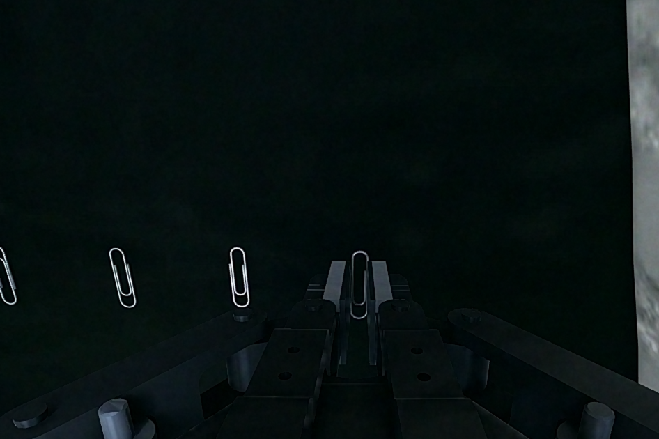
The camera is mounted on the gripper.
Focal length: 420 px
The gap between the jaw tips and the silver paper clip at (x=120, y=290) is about 4.2 inches.
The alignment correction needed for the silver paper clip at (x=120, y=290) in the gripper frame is 4.1 inches left and 0.4 inches down.
